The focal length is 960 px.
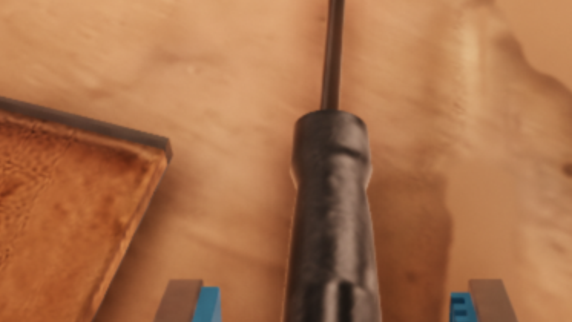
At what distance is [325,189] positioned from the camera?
195mm

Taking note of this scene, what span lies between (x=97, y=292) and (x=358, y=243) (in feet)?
0.170

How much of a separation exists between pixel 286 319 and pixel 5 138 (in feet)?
0.245

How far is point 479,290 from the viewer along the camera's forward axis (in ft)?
0.518

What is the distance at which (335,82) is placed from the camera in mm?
220

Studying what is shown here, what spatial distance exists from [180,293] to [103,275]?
35 mm

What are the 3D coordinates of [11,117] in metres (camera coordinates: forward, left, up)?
(0.212, 0.060, 0.010)

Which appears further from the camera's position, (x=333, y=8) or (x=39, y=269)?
(x=333, y=8)

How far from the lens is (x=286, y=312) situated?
0.183 m

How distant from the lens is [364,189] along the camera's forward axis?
0.200 m

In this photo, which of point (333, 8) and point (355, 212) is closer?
point (355, 212)

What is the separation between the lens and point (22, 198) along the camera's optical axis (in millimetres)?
200

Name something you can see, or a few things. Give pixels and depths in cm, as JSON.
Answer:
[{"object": "black screwdriver", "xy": [324, 203], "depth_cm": 19.3}]

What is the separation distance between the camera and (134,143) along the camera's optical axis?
0.207m

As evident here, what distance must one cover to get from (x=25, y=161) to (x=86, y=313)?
3.9 centimetres

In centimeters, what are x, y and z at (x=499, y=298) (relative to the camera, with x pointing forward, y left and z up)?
(15.5, -3.5, -2.3)

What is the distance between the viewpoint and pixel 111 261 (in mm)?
192
